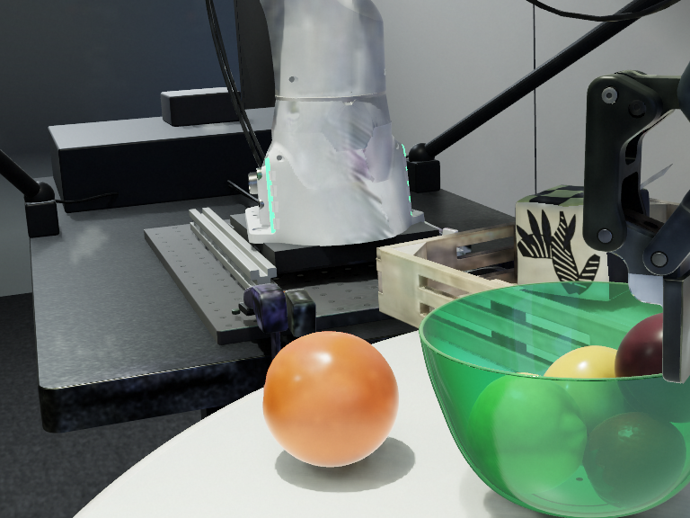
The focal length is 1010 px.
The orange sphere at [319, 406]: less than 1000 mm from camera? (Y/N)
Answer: Y
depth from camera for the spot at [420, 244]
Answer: 787 mm
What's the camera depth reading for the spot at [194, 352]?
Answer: 850 mm
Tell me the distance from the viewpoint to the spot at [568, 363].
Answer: 497 mm
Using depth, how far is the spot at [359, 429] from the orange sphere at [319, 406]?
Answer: 24 mm
